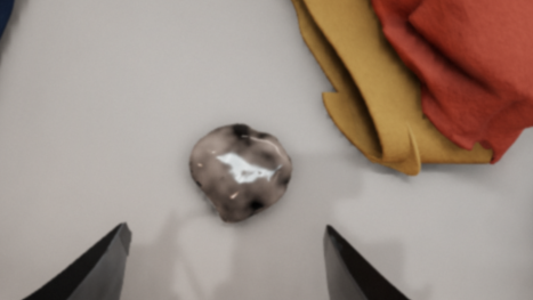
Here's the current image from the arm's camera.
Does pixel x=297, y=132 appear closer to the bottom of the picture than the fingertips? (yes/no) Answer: No.
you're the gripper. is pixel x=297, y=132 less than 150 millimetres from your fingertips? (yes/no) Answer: Yes.
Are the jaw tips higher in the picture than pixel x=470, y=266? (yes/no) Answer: Yes.
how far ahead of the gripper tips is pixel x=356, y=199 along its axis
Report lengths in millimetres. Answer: Looks like 45 millimetres.
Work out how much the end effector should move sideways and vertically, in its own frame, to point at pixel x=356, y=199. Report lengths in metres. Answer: Shift 0.065 metres right and 0.023 metres down.
